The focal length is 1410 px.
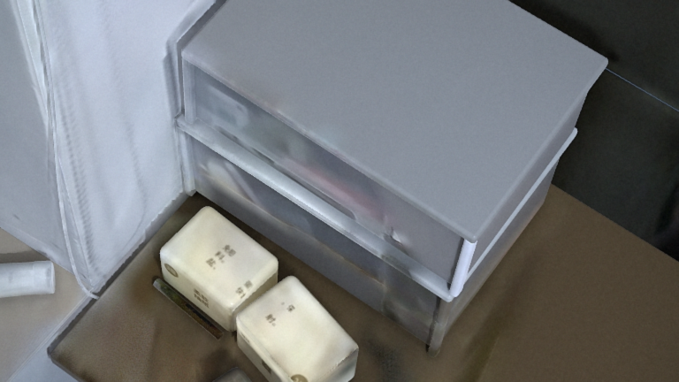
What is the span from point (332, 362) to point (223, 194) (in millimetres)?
295

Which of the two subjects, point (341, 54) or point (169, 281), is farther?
point (169, 281)

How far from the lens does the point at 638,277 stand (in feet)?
6.212

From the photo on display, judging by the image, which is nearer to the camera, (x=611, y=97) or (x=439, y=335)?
(x=439, y=335)

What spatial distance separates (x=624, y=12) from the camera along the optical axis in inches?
107.66

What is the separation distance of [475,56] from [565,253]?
391 mm

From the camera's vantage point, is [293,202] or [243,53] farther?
[293,202]

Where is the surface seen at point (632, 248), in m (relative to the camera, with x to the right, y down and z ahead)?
(0.397, 0.077, 1.915)

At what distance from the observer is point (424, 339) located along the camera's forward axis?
71.34 inches

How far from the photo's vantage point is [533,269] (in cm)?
189.2

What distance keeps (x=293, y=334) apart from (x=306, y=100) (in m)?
0.306

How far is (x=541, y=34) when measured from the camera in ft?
5.425

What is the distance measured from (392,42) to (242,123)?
0.203 m

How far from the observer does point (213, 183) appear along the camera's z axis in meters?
1.857

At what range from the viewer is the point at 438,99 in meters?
1.603

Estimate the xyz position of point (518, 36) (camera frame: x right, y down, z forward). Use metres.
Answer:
(0.209, -0.180, 1.650)

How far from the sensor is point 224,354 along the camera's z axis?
181.1 centimetres
